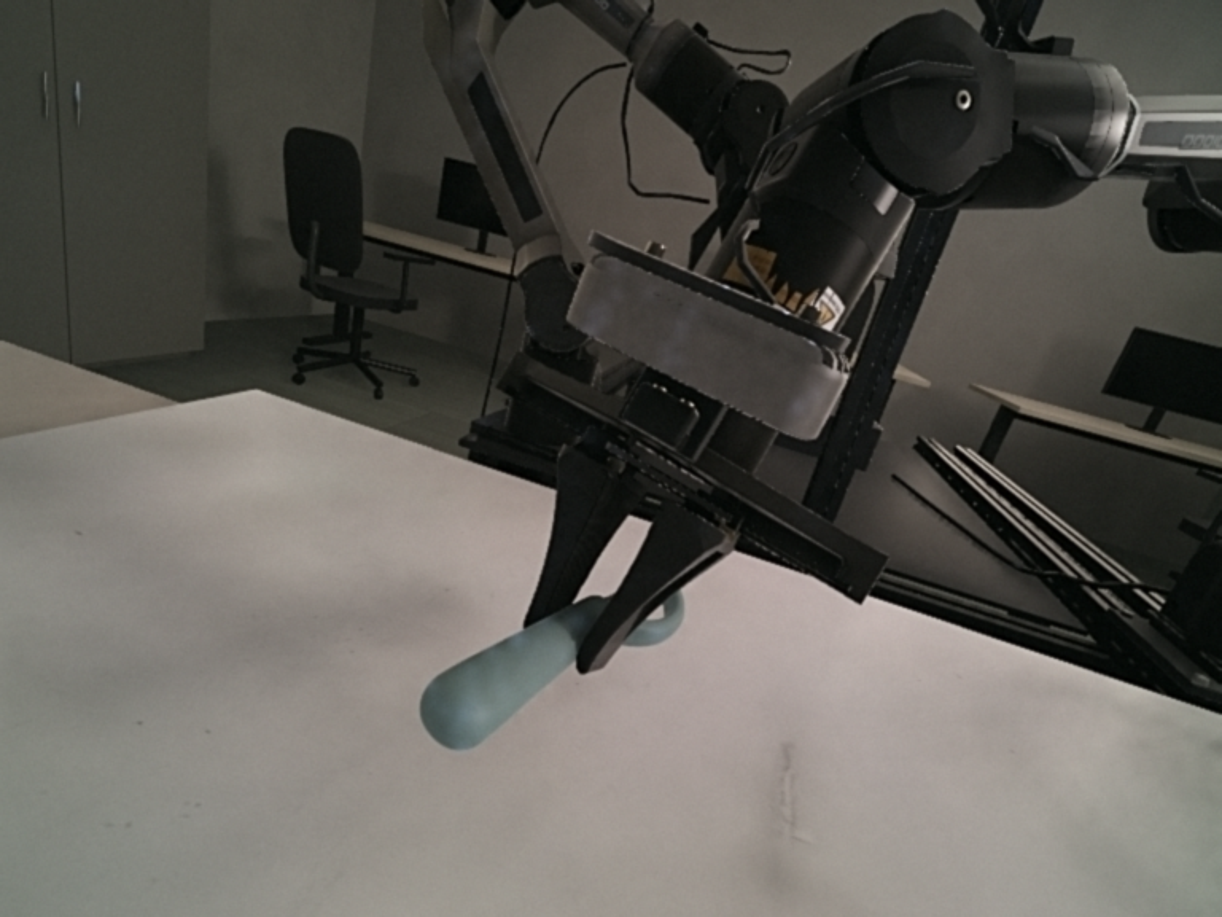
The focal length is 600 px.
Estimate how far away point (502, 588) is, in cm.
36.8
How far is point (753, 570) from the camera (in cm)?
47.4
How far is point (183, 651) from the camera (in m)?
0.26
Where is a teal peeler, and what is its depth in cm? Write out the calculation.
Pixel: (508, 666)
Edge pixels: (501, 640), (542, 689)
Span in pixels = √((542 - 501)² + (689 - 640)²) = 64 px
Actual span ≈ 2.1 cm
Depth = focal length × actual span / span in pixels = 600 × 2.1 / 64 = 19.7 cm
